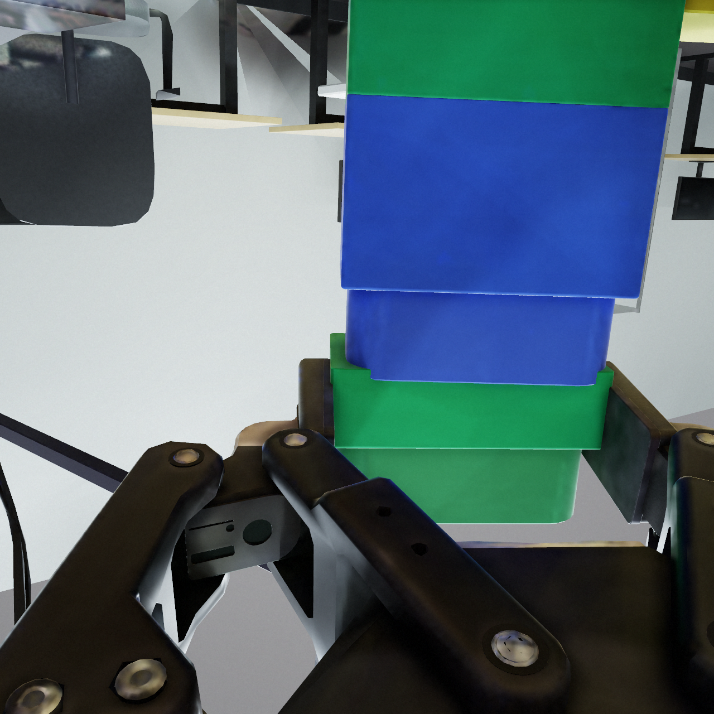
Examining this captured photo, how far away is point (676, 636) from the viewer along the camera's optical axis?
0.251 ft

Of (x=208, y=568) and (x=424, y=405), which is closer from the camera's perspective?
(x=208, y=568)

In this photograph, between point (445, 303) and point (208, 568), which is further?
point (445, 303)

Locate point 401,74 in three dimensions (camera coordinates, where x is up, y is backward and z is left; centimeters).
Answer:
(5.4, -12.8, -0.8)

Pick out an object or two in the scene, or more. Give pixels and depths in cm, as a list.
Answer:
- small blue toy block (556,203): 13.5 cm

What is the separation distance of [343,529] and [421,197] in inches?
2.81

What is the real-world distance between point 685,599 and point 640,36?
0.103 meters

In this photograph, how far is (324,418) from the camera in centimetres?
13.2

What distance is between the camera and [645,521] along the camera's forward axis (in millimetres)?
138

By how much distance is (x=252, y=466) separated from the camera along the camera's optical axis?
0.396 feet

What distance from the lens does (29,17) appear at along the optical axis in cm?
47.3

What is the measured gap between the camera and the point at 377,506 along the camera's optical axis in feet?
0.308

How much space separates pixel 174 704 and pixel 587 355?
0.360ft

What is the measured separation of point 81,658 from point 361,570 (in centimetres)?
3.5

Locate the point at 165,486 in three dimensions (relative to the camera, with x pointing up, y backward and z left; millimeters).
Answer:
(-20, -104, 30)

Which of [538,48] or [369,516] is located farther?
[538,48]

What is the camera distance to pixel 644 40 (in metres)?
0.127

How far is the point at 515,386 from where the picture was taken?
0.149 metres
